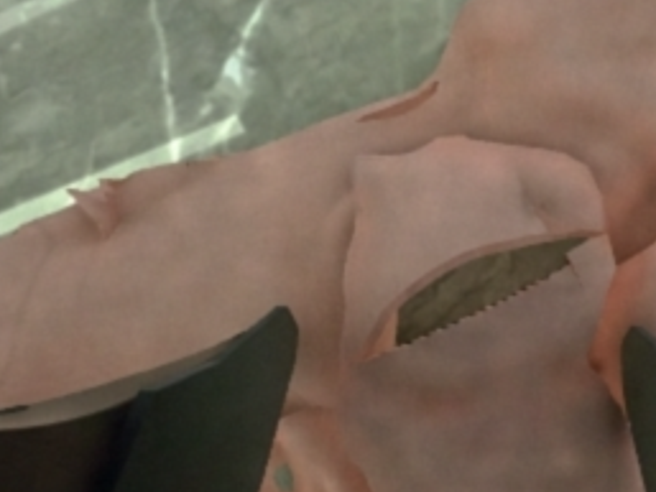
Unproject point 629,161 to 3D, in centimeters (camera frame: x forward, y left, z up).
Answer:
(14.6, -8.6, 2.4)

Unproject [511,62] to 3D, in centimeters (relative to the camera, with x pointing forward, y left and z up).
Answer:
(14.6, -5.1, 4.9)

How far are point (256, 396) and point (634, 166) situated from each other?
0.117m

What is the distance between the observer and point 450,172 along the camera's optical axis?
0.136 metres

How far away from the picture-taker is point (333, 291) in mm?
175

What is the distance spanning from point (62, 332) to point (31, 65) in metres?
0.125

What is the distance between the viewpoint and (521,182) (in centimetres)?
13.1

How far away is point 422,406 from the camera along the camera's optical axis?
131 mm

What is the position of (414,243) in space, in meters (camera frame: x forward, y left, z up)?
(0.133, -0.022, 0.001)

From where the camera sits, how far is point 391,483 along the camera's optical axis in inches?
5.74

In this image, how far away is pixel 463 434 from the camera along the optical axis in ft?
0.426

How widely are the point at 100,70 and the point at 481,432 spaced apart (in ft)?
0.645

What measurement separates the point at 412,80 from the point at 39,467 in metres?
0.171

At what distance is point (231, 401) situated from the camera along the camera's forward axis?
11.9 centimetres

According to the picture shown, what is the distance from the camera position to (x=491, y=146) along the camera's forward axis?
0.142m

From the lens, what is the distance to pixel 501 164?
134mm
